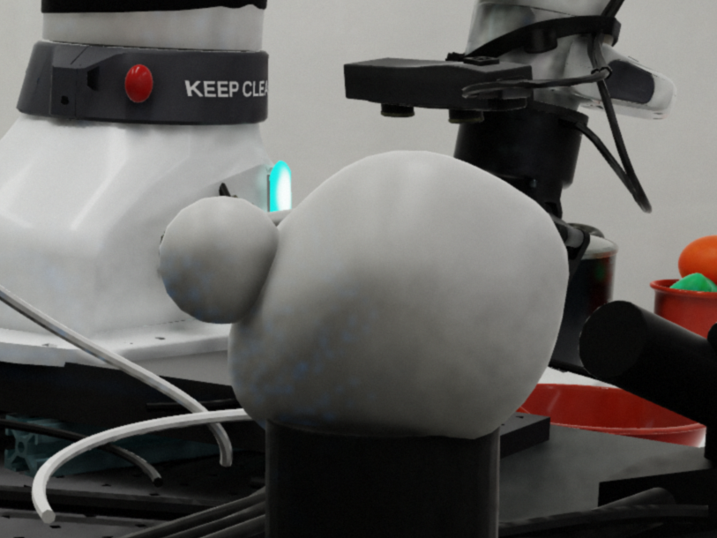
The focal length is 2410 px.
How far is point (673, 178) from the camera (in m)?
2.41
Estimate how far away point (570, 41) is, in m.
1.44
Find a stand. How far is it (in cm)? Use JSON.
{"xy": [419, 507], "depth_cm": 78.7}
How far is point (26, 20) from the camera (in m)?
2.50
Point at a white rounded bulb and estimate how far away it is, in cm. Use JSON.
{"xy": [331, 309], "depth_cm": 76.3}
